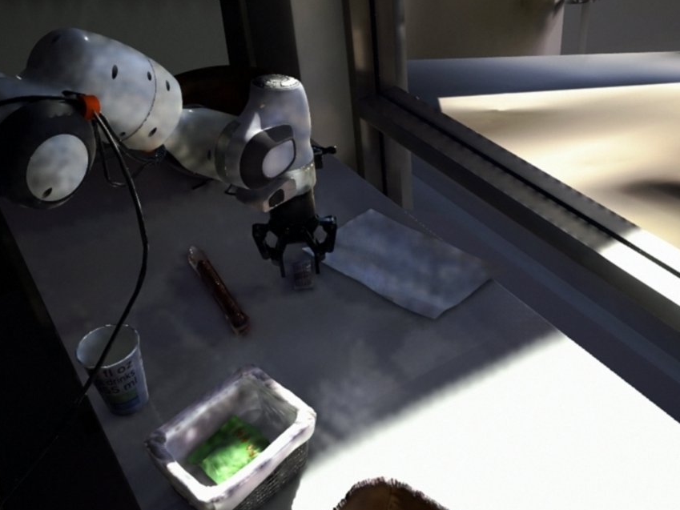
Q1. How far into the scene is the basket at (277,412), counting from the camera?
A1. 1.06 metres

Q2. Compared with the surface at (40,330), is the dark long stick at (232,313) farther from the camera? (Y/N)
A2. N

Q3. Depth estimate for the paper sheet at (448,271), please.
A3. 1.32 metres

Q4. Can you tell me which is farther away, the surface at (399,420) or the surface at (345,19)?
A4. The surface at (345,19)

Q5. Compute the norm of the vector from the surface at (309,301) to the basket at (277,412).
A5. 0.28 metres

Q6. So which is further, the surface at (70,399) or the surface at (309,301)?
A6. The surface at (70,399)

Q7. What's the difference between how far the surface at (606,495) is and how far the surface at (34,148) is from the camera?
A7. 0.24 metres

